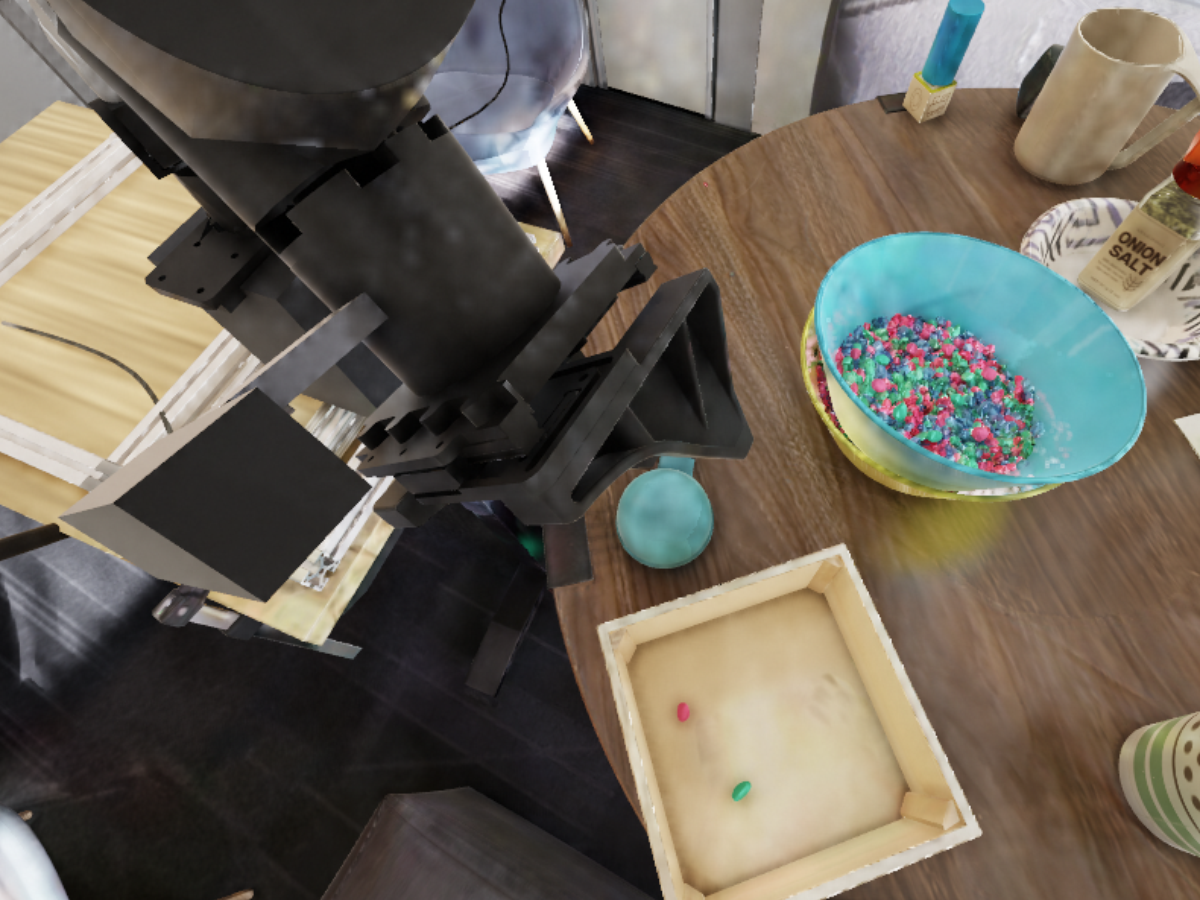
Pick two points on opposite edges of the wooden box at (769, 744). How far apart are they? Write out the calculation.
True size ≈ 13.2 cm
Edge pixels: (636, 789), (917, 695)
Size in pixels = √((917 - 636)² + (789 - 695)²) = 296 px
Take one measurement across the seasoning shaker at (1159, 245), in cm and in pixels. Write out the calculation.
True size ≈ 5.1 cm
Edge pixels: (1128, 214), (1180, 266)
Size in pixels = √((1180 - 1128)² + (266 - 214)²) = 74 px
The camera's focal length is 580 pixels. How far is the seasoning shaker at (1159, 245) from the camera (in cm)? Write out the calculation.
Distance = focal length · true size / size in pixels = 580 · 5.1 / 74 = 40.0 cm
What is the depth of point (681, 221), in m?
0.50
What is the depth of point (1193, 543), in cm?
35.7
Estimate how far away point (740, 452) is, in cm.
23.4
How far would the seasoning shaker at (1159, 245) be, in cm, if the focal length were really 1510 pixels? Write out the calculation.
Distance = focal length · true size / size in pixels = 1510 · 5.1 / 74 = 104.1 cm
